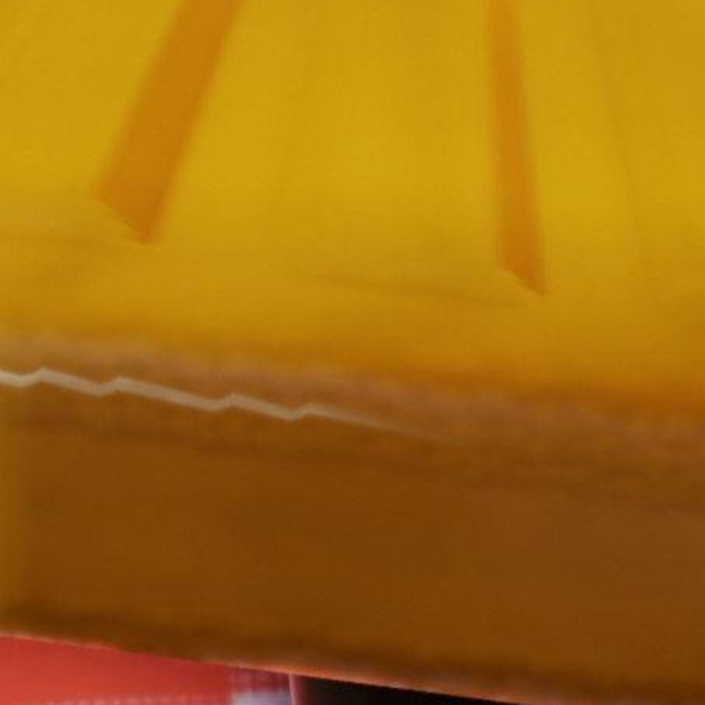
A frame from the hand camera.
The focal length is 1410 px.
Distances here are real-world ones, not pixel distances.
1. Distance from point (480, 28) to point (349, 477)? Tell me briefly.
About 34mm apart.
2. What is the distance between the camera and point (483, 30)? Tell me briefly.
Estimated at 74mm.
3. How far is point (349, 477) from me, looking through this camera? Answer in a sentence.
It's roughly 48mm from the lens.
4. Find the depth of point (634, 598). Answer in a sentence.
It's about 49mm away.
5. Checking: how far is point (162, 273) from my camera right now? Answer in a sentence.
I'd estimate 52mm.
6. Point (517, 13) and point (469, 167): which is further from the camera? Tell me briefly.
Point (517, 13), by depth.
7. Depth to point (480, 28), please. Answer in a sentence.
That's 74mm.
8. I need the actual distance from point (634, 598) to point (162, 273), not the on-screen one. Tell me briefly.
Somewhere around 20mm.
